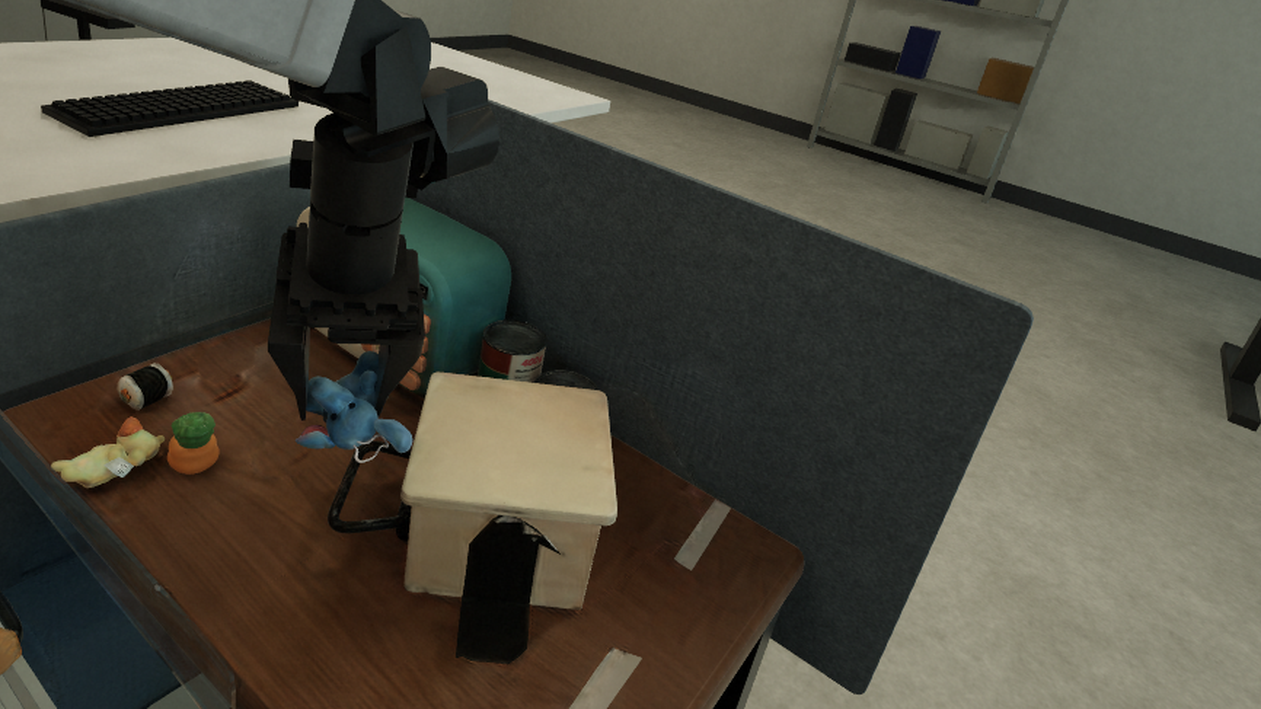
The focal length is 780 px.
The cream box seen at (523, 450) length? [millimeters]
206 millimetres
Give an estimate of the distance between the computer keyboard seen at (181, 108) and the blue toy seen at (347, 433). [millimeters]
896 millimetres
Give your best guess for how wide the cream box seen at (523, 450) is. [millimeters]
131 millimetres
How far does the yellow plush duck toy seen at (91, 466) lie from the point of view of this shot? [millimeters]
600 millimetres
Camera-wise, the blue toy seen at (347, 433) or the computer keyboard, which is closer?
the blue toy
